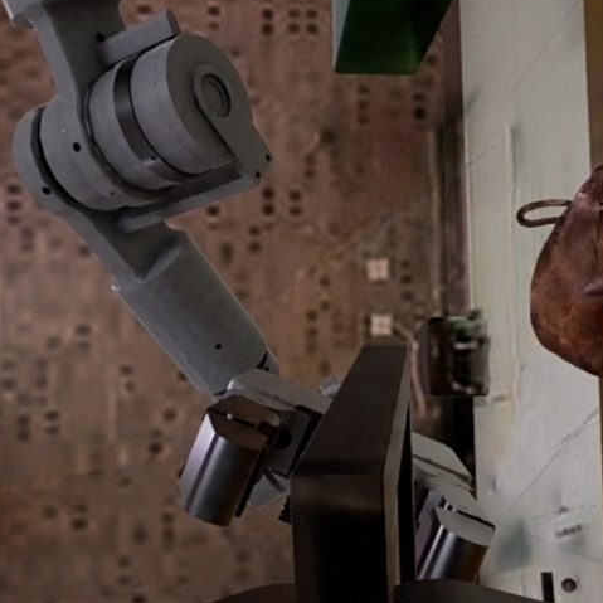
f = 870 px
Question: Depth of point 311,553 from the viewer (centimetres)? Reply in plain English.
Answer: Point 311,553 sits 13.9 centimetres from the camera.

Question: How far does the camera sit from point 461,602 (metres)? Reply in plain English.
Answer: Point 461,602 appears at a camera distance of 0.179 metres.

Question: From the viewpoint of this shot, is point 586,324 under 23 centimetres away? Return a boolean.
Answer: false

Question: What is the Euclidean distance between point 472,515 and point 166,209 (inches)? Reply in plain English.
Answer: Going straight from point 472,515 to point 166,209 covers 13.2 inches.

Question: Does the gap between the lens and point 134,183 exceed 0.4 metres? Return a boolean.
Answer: true

